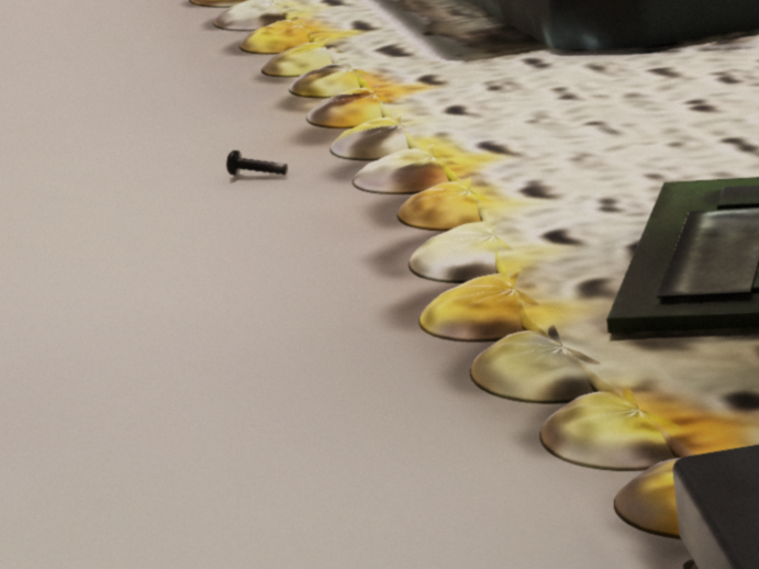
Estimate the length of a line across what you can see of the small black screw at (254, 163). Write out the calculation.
Real span ≈ 1.1 cm
Edge pixels: (226, 163), (281, 163)
Span in the image = 281 − 226 = 55 px
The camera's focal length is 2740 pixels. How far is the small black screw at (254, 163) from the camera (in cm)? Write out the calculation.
Distance = focal length × real span ÷ span in the image = 2740 × 1.1 ÷ 55 = 54.8 cm
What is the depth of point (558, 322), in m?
0.414
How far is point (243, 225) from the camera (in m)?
0.493
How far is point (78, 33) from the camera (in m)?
0.666
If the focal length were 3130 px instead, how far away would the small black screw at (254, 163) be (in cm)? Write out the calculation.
Distance = focal length × real span ÷ span in the image = 3130 × 1.1 ÷ 55 = 62.6 cm
